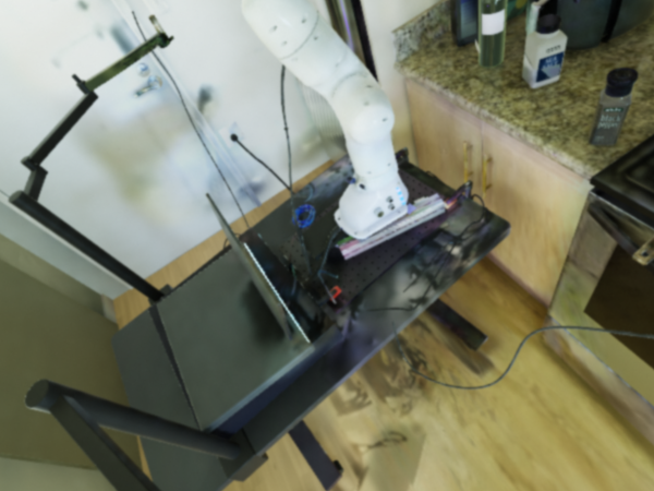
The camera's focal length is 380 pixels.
- Depth-wise, the dark rectangular panel @ (233, 336) or pixel (491, 452): which comes first?
- The dark rectangular panel @ (233, 336).
- Of the glass bottle @ (491, 50) and the sea salt container @ (547, 30), which is a longer way from the camera?
- The glass bottle.
- whether the pepper container @ (609, 112) is farther from the viewer than pixel (386, 363)
True or false?
- False.
